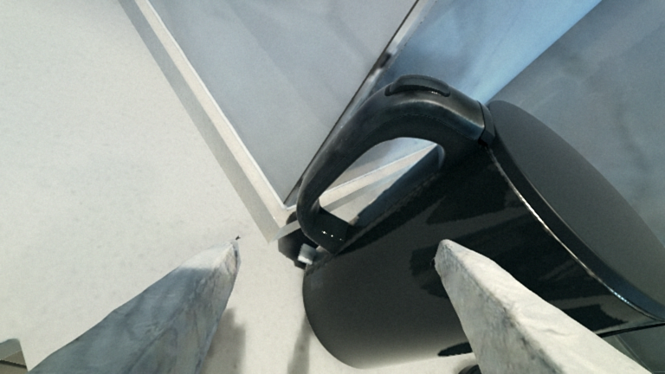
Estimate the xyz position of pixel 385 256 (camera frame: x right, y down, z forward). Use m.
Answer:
(0.034, 0.045, 0.170)

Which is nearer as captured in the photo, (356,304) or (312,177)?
(312,177)

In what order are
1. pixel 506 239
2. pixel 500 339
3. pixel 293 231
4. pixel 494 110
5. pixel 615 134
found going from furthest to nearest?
pixel 615 134 → pixel 293 231 → pixel 494 110 → pixel 506 239 → pixel 500 339

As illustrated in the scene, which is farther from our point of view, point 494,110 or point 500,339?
point 494,110

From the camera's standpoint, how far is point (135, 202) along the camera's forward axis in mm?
243

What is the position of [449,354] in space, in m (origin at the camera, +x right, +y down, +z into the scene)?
(0.079, 0.113, 0.177)

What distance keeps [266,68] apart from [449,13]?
0.477 feet

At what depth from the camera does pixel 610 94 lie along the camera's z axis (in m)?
0.368

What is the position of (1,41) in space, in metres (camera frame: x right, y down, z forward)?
(-0.336, -0.147, 0.267)

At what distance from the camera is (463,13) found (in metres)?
0.154

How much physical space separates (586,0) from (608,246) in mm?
359

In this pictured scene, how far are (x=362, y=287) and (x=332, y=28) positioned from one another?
17.6 cm

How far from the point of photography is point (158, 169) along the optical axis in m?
0.270

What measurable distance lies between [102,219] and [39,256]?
0.142ft

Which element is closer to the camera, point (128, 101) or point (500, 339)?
point (500, 339)

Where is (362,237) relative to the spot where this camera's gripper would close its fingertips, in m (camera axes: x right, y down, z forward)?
(0.022, 0.017, 0.113)

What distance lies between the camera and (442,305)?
14.5cm

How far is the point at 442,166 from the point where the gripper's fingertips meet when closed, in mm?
87

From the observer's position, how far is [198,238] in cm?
25.1

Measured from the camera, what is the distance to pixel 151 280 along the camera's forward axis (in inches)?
8.48

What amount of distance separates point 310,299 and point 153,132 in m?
0.247

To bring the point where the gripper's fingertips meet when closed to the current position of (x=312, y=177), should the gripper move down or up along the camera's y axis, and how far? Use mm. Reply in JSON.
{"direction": "up", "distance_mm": 26}

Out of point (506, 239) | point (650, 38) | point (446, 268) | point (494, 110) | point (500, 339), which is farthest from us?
point (650, 38)

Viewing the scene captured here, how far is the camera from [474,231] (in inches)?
4.85

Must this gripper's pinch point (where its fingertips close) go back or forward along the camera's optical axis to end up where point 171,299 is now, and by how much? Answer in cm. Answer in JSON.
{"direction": "back", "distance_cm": 3.1}

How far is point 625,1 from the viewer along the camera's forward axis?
337mm

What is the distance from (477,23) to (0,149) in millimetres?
381
